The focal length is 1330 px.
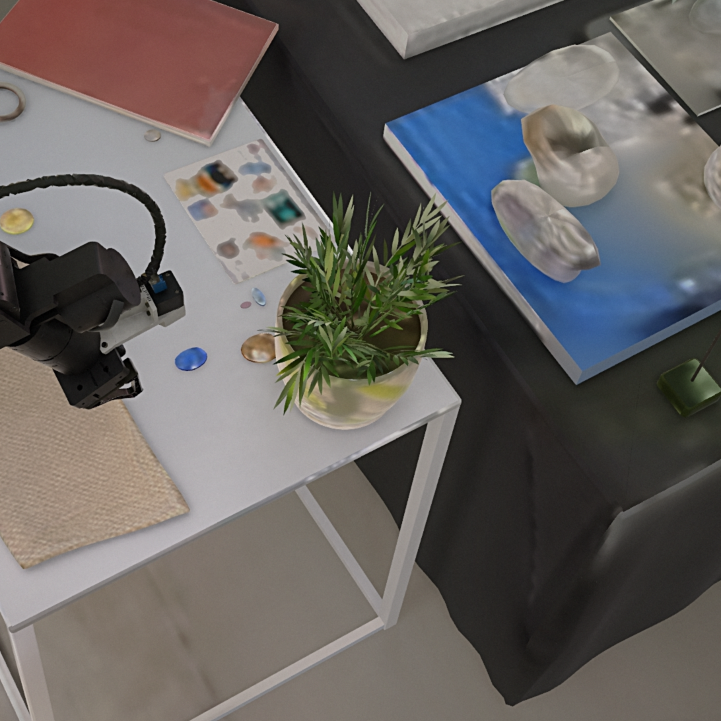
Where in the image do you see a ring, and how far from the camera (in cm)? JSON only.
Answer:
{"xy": [22, 103], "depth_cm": 189.5}

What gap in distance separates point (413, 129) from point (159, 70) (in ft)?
1.262

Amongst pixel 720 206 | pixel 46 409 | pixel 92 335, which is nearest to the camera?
pixel 92 335

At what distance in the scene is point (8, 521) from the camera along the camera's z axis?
1.553 metres

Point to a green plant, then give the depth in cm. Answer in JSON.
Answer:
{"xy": [333, 316], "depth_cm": 154.9}

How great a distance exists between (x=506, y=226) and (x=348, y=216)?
0.386 metres

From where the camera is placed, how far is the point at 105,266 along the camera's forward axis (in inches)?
44.94

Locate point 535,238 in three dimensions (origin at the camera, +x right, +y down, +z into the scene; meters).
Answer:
(0.235, -0.164, 1.791)

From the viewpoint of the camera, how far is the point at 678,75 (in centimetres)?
210.1

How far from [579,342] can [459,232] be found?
245 mm

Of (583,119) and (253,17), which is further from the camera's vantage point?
(253,17)

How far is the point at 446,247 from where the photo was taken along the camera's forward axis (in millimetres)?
1386

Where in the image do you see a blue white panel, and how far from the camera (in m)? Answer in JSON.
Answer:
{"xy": [685, 215], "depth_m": 1.908}

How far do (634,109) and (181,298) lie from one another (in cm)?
100.3

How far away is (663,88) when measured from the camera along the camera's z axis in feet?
6.695

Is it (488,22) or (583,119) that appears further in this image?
(488,22)

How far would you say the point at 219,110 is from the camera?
192.0 centimetres

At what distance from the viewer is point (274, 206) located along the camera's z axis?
1.850 m

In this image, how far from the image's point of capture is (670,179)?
6.372 ft

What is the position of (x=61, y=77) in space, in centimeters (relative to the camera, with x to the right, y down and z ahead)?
(-43.5, -41.2, 192.5)

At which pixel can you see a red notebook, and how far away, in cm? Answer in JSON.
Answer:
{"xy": [170, 67], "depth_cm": 195.5}
